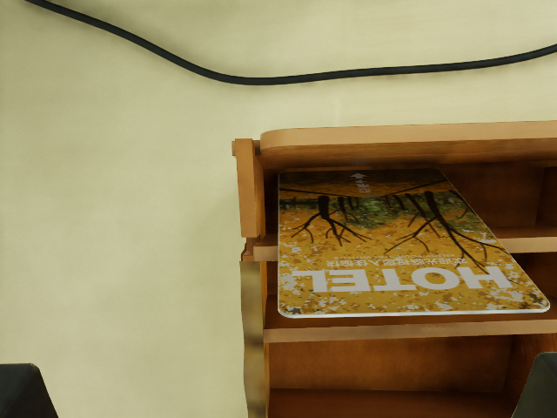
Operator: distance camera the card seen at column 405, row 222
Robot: 0.15 meters
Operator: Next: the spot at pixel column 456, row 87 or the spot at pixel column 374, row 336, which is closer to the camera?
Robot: the spot at pixel column 374, row 336
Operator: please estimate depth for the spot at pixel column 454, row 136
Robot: 0.12 meters
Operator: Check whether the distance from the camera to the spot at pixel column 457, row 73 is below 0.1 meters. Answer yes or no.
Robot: no
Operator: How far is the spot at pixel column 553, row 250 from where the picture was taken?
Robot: 0.14 meters
